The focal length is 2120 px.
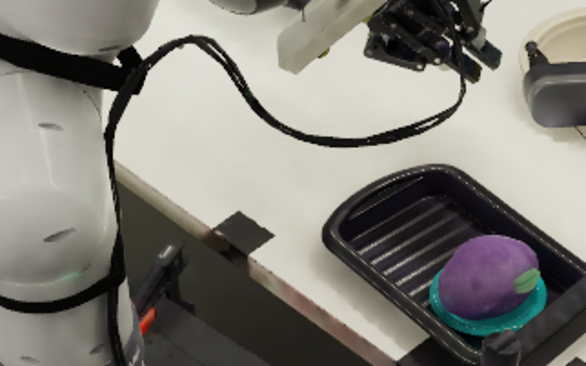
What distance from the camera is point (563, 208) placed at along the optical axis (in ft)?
6.232

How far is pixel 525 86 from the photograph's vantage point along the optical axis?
1318 millimetres

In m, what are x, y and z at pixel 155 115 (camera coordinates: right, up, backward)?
(-0.132, 0.065, -2.036)

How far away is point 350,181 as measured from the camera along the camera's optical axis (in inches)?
76.63

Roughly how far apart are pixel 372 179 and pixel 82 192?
58.6 cm

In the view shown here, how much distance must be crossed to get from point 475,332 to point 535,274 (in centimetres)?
7.1

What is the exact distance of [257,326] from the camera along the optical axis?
289.6cm

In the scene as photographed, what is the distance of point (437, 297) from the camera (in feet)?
5.916

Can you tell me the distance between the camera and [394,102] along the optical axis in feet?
6.649

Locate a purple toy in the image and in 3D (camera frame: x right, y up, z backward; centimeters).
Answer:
(488, 275), at (16.2, -7.7, -175.6)

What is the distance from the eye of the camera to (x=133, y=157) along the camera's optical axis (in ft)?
6.536

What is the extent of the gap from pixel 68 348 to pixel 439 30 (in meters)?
0.518

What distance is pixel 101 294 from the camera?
1.533m

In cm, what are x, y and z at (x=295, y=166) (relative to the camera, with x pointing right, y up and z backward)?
(0.3, 1.5, -196.7)
